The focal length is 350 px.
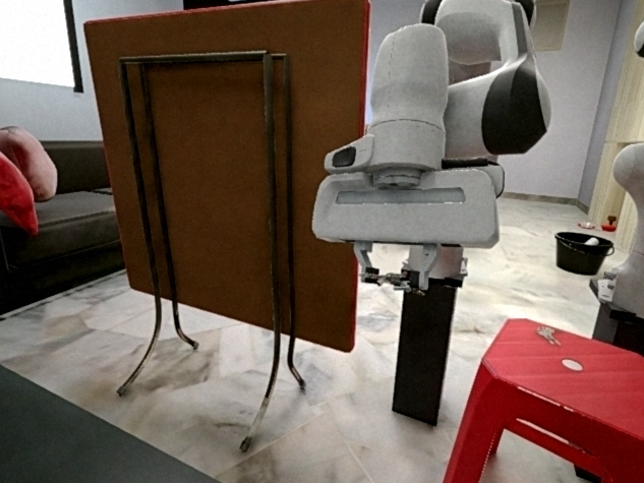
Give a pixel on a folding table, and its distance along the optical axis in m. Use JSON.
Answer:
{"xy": [247, 76], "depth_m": 0.858}

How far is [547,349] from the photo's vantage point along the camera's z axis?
27.27 inches

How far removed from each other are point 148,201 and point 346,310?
73.8cm

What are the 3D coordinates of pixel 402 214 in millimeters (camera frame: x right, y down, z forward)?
(84, -29, 357)

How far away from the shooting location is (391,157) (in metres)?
0.345

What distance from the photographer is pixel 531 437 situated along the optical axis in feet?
2.946

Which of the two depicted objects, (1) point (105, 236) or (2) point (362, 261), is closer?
(2) point (362, 261)

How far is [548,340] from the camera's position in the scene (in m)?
0.718

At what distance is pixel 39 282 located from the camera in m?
1.696

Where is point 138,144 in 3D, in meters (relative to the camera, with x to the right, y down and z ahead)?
(-0.566, -0.303, 1.096)

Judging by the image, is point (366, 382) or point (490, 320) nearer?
point (366, 382)

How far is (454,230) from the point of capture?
328 mm

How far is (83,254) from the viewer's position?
1.864 meters

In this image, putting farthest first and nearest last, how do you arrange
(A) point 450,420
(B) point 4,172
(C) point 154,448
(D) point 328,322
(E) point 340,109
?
(B) point 4,172, (A) point 450,420, (D) point 328,322, (E) point 340,109, (C) point 154,448

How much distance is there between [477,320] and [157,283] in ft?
4.624

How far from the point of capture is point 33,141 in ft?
4.992

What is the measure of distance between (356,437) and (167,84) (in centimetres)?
113.9

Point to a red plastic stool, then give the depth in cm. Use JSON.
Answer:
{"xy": [618, 393], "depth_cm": 57.8}

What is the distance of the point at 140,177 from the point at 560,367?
1172 millimetres
